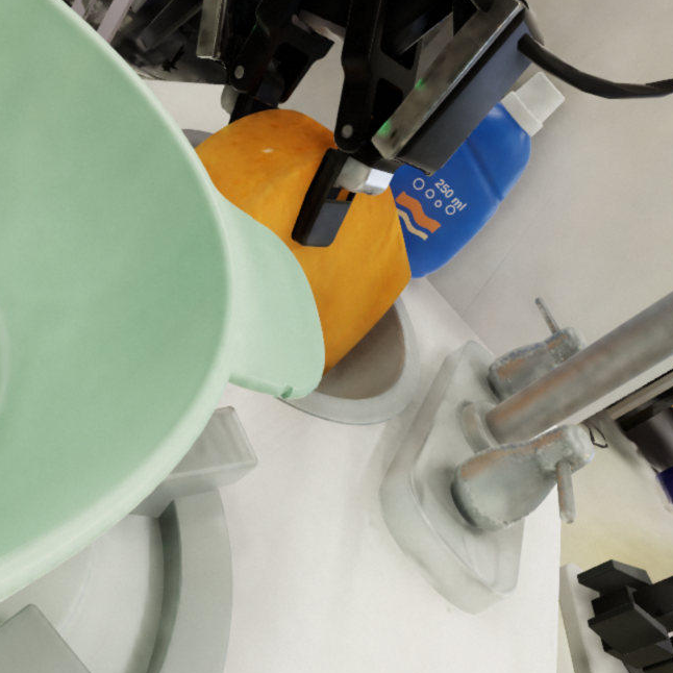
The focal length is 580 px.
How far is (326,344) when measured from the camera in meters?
0.279

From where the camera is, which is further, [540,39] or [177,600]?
[540,39]

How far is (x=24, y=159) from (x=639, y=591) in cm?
87.1

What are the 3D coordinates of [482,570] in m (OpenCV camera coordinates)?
(0.050, 0.080, 0.198)

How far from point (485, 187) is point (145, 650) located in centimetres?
26.0

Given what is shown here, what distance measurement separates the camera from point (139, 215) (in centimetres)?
10.7

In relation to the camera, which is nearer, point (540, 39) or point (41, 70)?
point (41, 70)

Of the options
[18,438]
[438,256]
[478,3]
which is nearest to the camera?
[18,438]

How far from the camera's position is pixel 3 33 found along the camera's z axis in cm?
10.4

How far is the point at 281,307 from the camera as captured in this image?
9.4 centimetres

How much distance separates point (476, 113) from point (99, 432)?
0.515ft

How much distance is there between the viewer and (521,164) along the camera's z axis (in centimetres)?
29.9

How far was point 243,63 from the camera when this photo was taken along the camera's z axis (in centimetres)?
22.1

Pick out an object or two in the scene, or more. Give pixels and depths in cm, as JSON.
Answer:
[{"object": "tap knob", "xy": [484, 485], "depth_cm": 19.9}]

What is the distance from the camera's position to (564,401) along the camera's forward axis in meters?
0.230

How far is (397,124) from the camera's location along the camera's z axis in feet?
0.595

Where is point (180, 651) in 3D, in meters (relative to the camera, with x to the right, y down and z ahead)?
(-0.031, 0.062, 0.116)

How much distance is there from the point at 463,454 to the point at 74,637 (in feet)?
0.537
